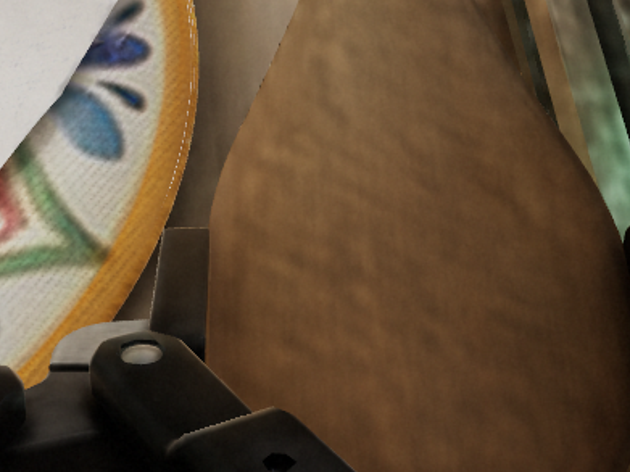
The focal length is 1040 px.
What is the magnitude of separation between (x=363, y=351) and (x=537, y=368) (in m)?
0.03

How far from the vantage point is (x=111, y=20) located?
0.28 meters

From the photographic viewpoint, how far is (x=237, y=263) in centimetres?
15.7

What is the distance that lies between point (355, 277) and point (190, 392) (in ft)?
0.17

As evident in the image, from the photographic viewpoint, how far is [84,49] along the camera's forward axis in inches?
10.23

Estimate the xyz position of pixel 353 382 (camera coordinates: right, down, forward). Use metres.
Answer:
(0.005, 0.021, 0.149)

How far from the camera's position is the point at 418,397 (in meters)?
0.15

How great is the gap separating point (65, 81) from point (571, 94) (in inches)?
6.69

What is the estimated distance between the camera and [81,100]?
0.27m

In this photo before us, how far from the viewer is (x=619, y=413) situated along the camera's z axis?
0.503 feet

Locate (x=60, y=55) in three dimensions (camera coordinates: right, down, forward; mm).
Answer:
(-65, -46, 261)

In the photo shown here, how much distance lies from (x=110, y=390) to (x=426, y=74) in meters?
0.09

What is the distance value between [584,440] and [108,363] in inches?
2.80

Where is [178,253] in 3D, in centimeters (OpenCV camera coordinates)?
(-2.0, 0.3, 14.9)

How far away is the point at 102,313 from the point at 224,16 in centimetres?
10.4

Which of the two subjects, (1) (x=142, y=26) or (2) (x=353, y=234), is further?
(1) (x=142, y=26)

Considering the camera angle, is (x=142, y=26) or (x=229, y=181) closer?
(x=229, y=181)

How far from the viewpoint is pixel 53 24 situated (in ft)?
0.87

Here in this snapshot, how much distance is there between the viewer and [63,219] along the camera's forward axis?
0.25 m

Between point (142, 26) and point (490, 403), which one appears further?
point (142, 26)

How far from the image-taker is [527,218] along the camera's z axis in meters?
0.17
